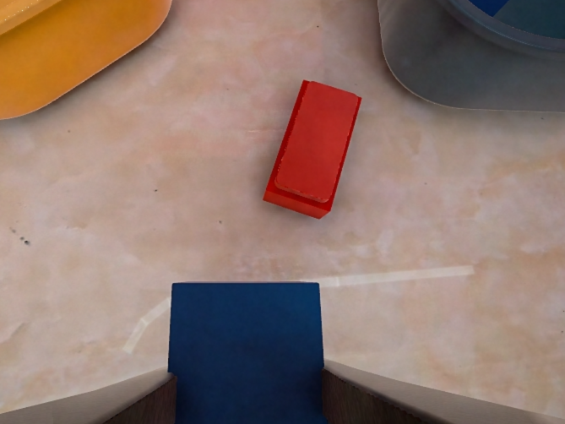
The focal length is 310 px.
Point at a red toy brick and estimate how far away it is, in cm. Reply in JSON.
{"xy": [321, 118], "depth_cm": 15.3}
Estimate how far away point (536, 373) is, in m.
0.148
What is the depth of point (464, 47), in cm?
13.4
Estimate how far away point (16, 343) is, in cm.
14.7
